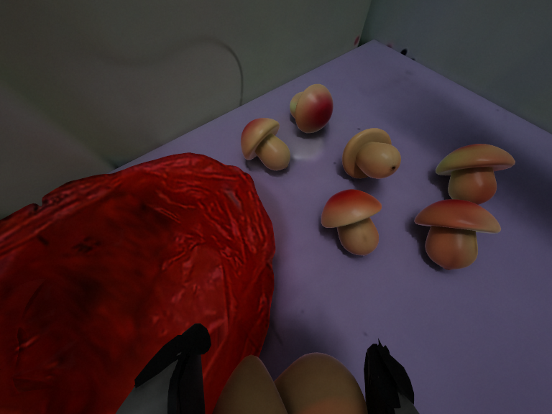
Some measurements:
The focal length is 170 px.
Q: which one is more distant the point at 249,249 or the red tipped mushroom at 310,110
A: red tipped mushroom at 310,110
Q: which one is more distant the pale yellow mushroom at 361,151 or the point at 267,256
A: pale yellow mushroom at 361,151
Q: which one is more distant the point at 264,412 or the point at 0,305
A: point at 0,305
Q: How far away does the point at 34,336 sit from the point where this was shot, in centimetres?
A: 17.8
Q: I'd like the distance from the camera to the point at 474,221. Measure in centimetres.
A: 16.7
